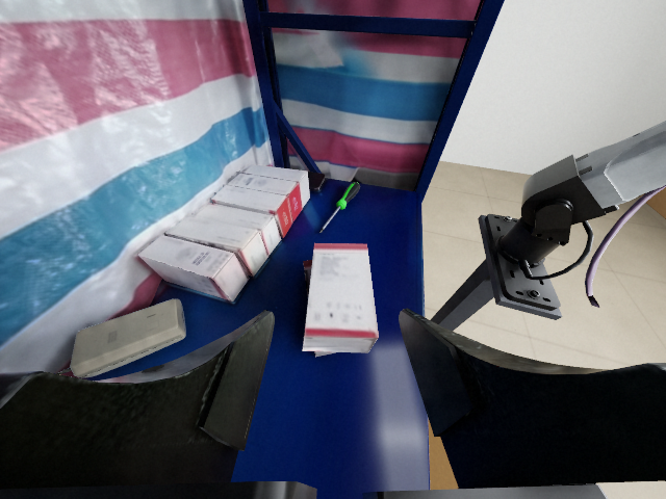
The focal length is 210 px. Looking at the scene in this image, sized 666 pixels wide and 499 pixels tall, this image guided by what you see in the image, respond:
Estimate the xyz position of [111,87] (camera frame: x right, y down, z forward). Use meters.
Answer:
(-0.248, -0.182, 0.238)

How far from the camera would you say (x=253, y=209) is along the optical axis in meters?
0.364

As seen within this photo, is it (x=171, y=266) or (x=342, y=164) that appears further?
(x=342, y=164)

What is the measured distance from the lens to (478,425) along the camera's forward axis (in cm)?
7.3

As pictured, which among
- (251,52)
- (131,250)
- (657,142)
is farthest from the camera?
(251,52)

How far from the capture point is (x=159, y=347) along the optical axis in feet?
0.863

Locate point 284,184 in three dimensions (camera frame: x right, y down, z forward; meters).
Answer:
(-0.094, -0.126, 0.411)

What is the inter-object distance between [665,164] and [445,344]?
1.092 feet

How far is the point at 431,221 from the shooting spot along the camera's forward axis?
1.543 m

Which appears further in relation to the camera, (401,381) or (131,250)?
(131,250)

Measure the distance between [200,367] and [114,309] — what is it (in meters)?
0.333

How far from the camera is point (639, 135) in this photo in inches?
8.89

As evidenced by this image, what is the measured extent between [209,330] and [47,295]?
0.162 metres

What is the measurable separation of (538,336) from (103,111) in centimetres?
156.6

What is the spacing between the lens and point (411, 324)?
122mm

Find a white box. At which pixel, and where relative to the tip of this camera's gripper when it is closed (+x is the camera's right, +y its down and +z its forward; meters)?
[336,281], offset (0.003, -0.003, 0.102)

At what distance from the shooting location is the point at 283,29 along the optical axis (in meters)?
0.448

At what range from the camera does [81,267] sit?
246 millimetres
